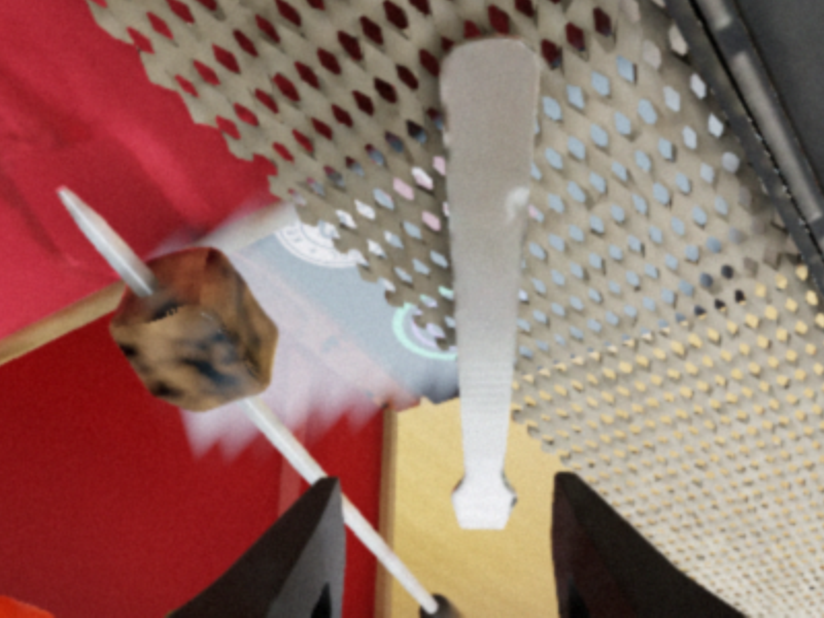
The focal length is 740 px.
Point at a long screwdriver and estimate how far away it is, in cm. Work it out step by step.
Position in the image: (200, 345)
Edges: (136, 370), (251, 290)
Apparent size = √((251 − 136)² + (370 − 290)²) = 140 px
Real size ≈ 1.9 cm
Distance = focal length × real size / apparent size = 740 × 1.9 / 140 = 10.0 cm
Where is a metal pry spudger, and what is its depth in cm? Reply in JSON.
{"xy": [501, 116], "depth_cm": 8.2}
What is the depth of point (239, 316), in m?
0.10
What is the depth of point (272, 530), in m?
0.09
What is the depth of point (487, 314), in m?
0.11
